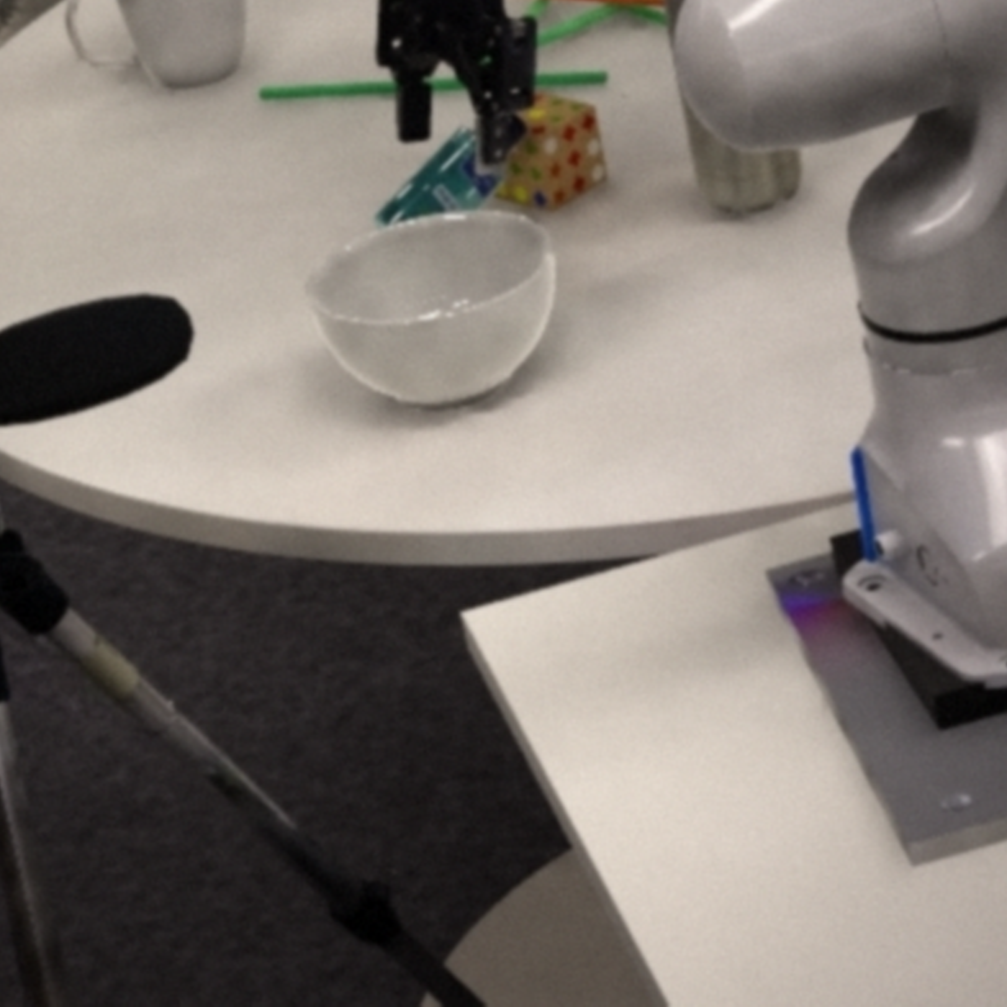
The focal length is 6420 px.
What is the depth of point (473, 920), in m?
4.816
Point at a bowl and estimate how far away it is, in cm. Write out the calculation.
Pixel: (453, 296)
Opposite edges: (311, 310), (549, 310)
Apparent size = 549 - 311 = 238 px
Physical size ~ 14.4 cm
Distance from the camera = focal length * physical size / apparent size = 6420 * 14.4 / 238 = 388.4 cm
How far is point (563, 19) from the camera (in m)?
4.422
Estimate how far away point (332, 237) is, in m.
4.182
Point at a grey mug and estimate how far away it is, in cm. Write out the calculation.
Pixel: (186, 1)
Opposite edges: (66, 3), (249, 3)
Apparent size = 249 - 66 = 183 px
Physical size ~ 12.6 cm
Distance from the camera = focal length * physical size / apparent size = 6420 * 12.6 / 183 = 442.0 cm
